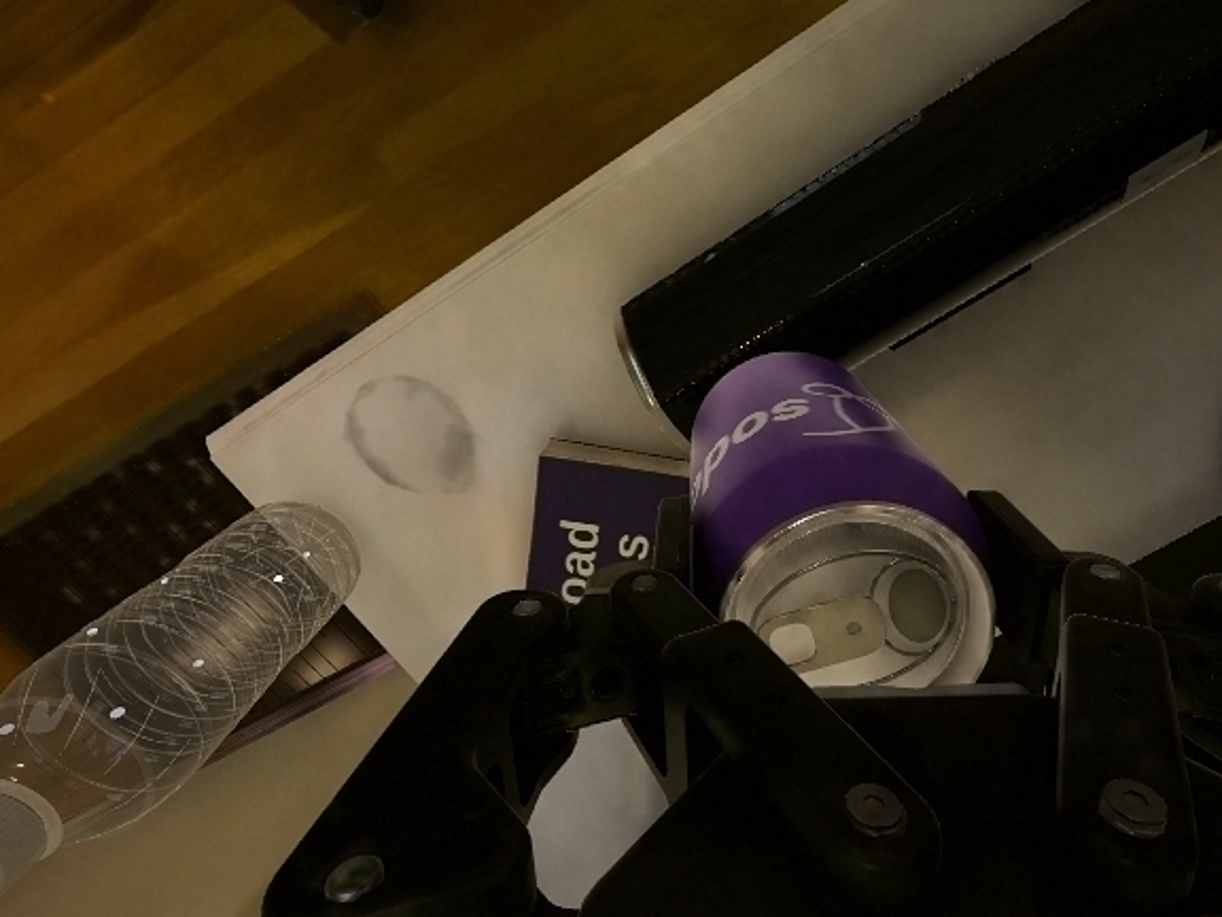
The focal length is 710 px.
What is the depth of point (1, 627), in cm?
114.2
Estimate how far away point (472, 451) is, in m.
0.36
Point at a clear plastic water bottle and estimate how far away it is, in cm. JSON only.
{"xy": [94, 699], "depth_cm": 22.4}
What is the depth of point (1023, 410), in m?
0.36
